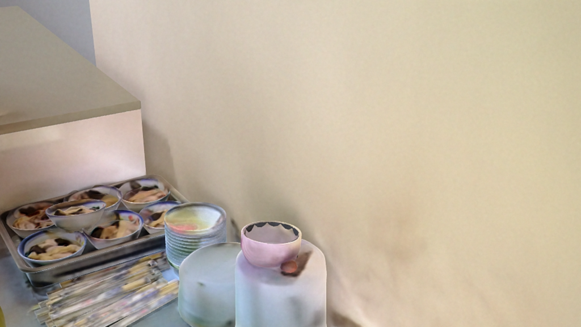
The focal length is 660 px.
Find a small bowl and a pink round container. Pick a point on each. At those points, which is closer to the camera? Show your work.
Small bowl: at (42, 246), depth ≈ 134.9 cm
Pink round container: at (255, 252), depth ≈ 102.0 cm
Comparison: 102.0 < 134.9
Closer to the camera: pink round container
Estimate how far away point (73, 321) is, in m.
1.197
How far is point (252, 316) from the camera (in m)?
1.042
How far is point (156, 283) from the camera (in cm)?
129.4
